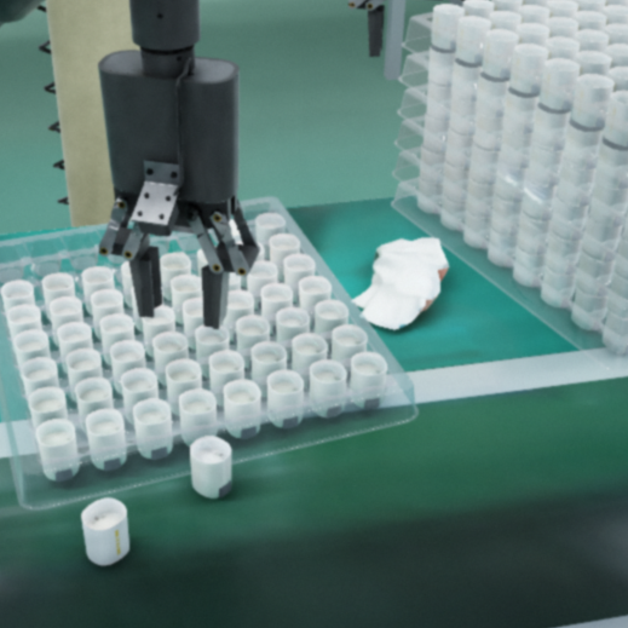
[request] Can you tell how far the white casing at <111, 519> is from the camera?
[reply] Approximately 74.0 cm.
[request] The white crumpled cloth at <425, 265> — depth?
[reply] Approximately 100.7 cm.
[request] So how far away from us is the point at <292, 459> in this picture?
[reply] Approximately 82.9 cm.
[request] What's the range from the camera to the point at <186, 36>?
[reply] Approximately 70.5 cm.
[request] Give an estimate of the distance between the white crumpled cloth at <425, 265> and the white casing at <111, 519>.
[reply] Approximately 40.7 cm.
[request] How much more depth does the point at <543, 449> have than the point at <196, 16>?
[reply] Approximately 14.0 cm.
